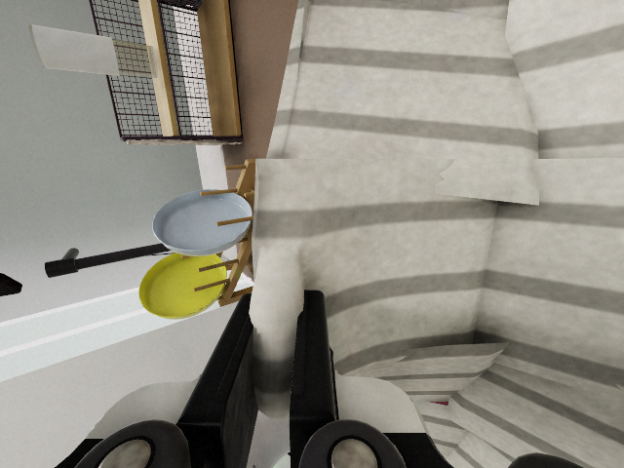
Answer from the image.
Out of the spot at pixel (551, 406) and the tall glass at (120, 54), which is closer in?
the spot at pixel (551, 406)
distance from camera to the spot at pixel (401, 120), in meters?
0.090 m
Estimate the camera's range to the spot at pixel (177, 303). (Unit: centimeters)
58.0 cm
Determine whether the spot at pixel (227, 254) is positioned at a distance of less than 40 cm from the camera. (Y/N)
N
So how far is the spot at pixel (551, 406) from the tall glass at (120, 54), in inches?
28.6 in
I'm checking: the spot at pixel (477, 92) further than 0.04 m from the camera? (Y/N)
Y
